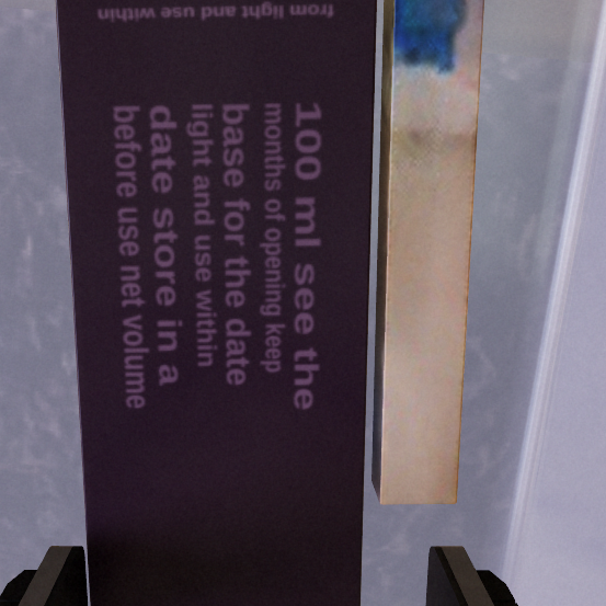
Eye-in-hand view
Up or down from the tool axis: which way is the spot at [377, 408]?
up
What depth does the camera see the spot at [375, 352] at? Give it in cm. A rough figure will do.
16
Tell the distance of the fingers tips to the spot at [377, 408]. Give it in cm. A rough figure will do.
5
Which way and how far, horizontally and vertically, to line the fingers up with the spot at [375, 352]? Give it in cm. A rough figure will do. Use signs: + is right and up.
+3, +5
